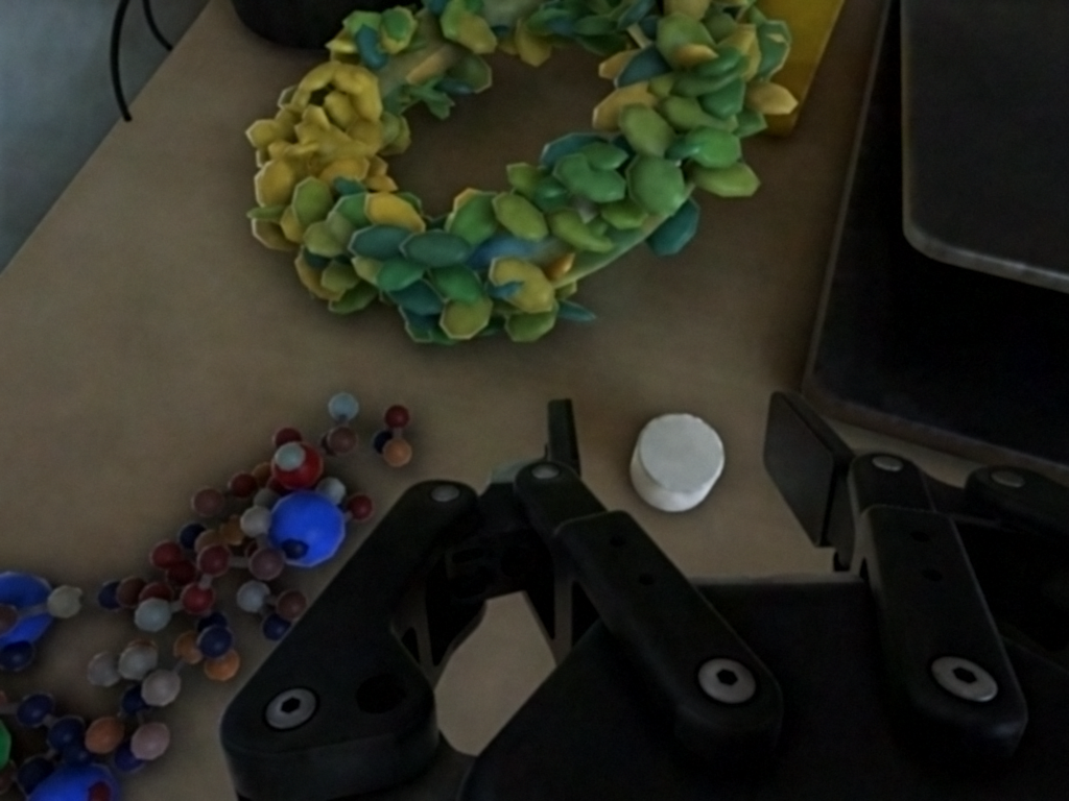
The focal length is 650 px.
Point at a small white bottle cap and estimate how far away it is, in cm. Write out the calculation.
Position in the image: (665, 466)
Endpoints: (654, 505), (697, 418)
Apparent span = √((697 − 654)² + (505 − 418)²) = 97 px
Real span ≈ 3.1 cm
Distance from the camera = focal length × real span / apparent span = 650 × 3.1 / 97 = 20.8 cm
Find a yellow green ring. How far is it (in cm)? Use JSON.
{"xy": [563, 231], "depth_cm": 19.0}
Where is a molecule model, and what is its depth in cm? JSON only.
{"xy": [282, 511], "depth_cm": 18.5}
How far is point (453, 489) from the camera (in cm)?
11.7
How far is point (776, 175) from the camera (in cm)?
26.8
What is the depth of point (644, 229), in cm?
19.8
